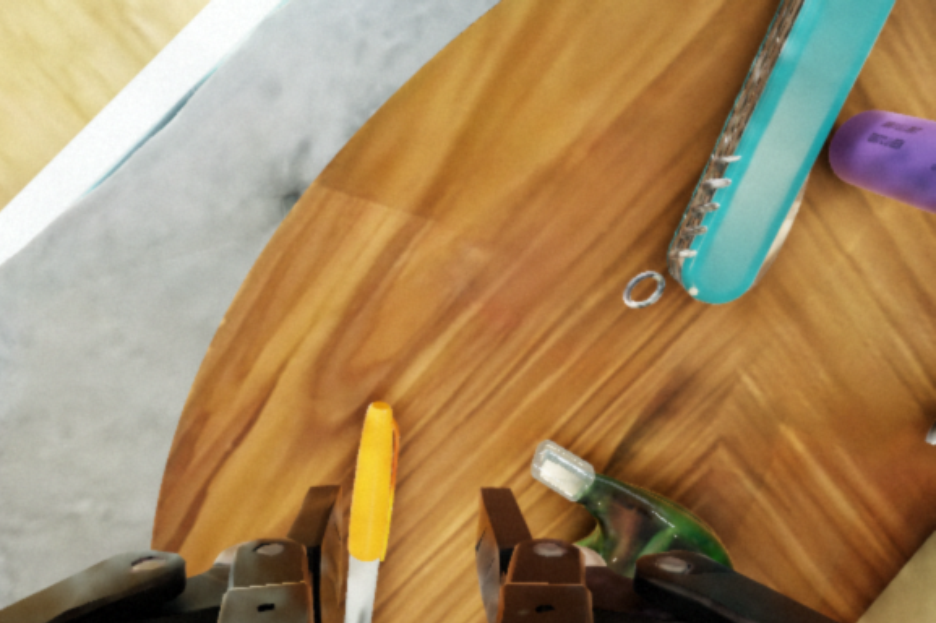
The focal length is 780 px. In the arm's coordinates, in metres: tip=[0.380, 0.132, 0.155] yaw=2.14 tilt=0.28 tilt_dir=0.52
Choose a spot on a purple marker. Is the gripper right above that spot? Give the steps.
Purple marker: at (899, 140)
Going straight down, the gripper lands at: (413, 405)
Gap right in the image ≈ 0.107 m
Gap up in the image ≈ 0.080 m
Image right, in the arm's axes = (cos(yaw), sin(yaw)) = (cos(2.14), sin(2.14)) = (-0.539, 0.842)
Image up, in the arm's axes = (-sin(yaw), cos(yaw)) = (-0.842, -0.539)
Move = gap right × image right + gap up × image up = 0.107 × (-0.539, 0.842) + 0.080 × (-0.842, -0.539) = (-0.125, 0.047) m
Goal = tip + move = (0.380, 0.132) + (-0.125, 0.047) = (0.255, 0.179) m
Distance to move = √((-0.125)² + 0.047²) = 0.134 m
Lined up (within 0.02 m)? 0.134 ≥ 0.02, so no
